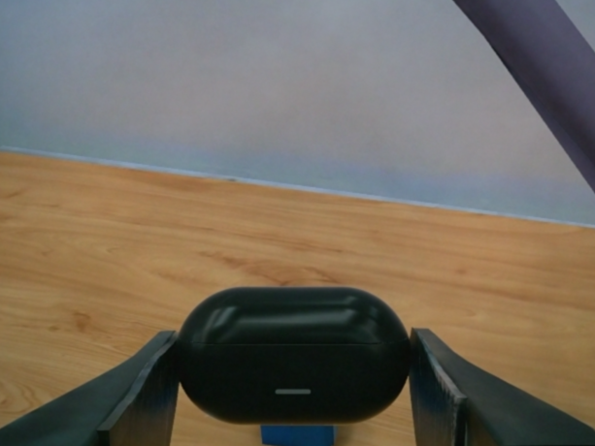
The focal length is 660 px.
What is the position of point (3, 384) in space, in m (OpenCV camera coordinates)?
(-0.201, 0.110, 0.448)

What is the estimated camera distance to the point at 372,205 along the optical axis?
2.077 ft

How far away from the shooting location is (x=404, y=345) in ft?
0.607

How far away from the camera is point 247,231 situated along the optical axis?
1.977 feet

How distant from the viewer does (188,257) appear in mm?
570

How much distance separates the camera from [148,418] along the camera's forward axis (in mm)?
159

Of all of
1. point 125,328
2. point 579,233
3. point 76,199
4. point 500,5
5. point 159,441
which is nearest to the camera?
point 500,5

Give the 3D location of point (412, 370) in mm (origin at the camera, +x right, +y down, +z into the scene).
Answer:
(33, 43, 192)

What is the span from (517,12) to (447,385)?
125 mm

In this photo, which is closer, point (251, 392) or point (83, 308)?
point (251, 392)

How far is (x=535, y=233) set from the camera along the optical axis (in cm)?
57.8

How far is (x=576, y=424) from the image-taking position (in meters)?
0.131

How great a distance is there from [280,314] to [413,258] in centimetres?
38.6

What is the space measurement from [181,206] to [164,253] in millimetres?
83

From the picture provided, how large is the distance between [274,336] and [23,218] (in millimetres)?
531

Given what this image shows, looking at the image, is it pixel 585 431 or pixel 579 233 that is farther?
pixel 579 233

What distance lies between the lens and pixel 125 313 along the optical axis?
0.508 metres

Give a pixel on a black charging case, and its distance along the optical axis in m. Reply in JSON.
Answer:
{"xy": [318, 358], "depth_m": 0.181}
